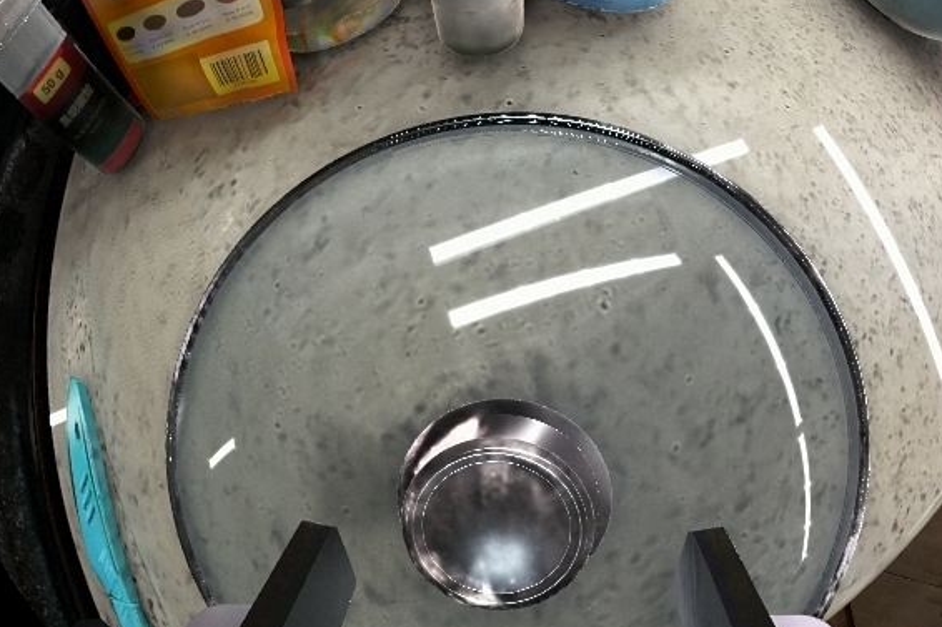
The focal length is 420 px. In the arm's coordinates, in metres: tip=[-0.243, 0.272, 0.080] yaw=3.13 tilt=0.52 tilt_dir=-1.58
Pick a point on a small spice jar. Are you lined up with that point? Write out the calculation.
Small spice jar: pixel (80, 95)
Where the gripper would land: (514, 528)
Offset right in the image: about -0.220 m
Offset up in the image: about 0.148 m
Image right, in the arm's axes = (cos(yaw), sin(yaw)) = (cos(3.13), sin(3.13)) = (-1.000, 0.012)
Image up, in the arm's axes = (-sin(yaw), cos(yaw)) = (-0.012, -1.000)
Move = offset right * image right + offset up * image up = -0.220 * (-1.000, 0.012) + 0.148 * (-0.012, -1.000) = (0.218, -0.151) m
New position = tip + move = (-0.243, 0.272) + (0.218, -0.151) = (-0.025, 0.121) m
Distance to move = sqrt(0.218^2 + (-0.151)^2) = 0.265 m
Lined up (within 0.02 m)? 0.265 >= 0.02, so no
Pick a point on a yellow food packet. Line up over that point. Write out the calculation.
Yellow food packet: pixel (212, 22)
Where the gripper would land: (514, 528)
Offset right in the image: about -0.137 m
Offset up in the image: about 0.176 m
Image right, in the arm's axes = (cos(yaw), sin(yaw)) = (cos(3.13), sin(3.13)) = (-1.000, 0.012)
Image up, in the arm's axes = (-sin(yaw), cos(yaw)) = (-0.012, -1.000)
Move = offset right * image right + offset up * image up = -0.137 * (-1.000, 0.012) + 0.176 * (-0.012, -1.000) = (0.135, -0.178) m
New position = tip + move = (-0.243, 0.272) + (0.135, -0.178) = (-0.108, 0.094) m
Distance to move = sqrt(0.135^2 + (-0.178)^2) = 0.223 m
Lined up before the move (within 0.02 m)? 0.223 >= 0.02, so no
